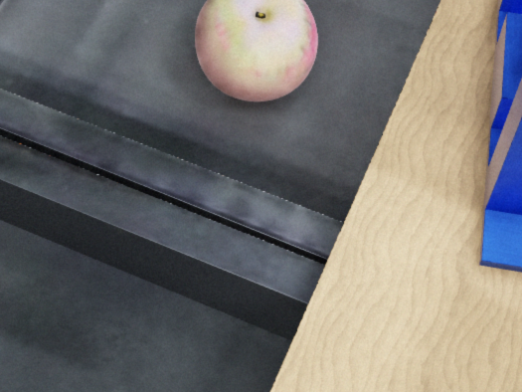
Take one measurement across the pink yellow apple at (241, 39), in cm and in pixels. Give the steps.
True size: about 8.2 cm
Endpoints: (194, 39), (317, 39)
Size in the image = 317 - 194 = 123 px
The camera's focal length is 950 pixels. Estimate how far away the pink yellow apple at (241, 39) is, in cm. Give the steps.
Distance = focal length * true size / size in the image = 950 * 8.2 / 123 = 63.3 cm
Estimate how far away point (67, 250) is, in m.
0.61
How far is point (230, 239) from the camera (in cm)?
53.7
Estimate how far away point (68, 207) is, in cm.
54.8
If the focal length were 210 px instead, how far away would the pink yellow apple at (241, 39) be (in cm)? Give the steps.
Distance = focal length * true size / size in the image = 210 * 8.2 / 123 = 14.0 cm
